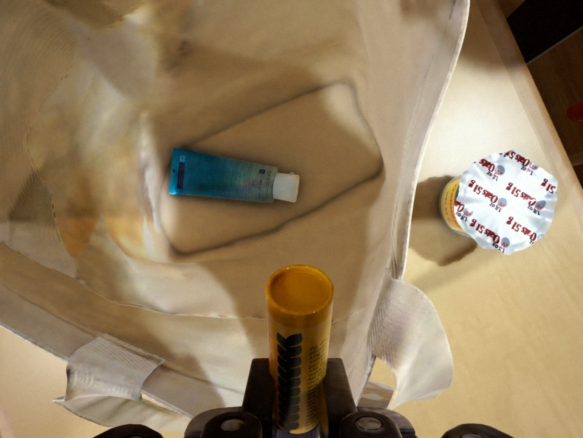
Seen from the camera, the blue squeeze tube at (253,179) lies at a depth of 18.8 inches.
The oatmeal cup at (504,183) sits 16.7 inches from the camera.
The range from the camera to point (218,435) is 3.2 inches.
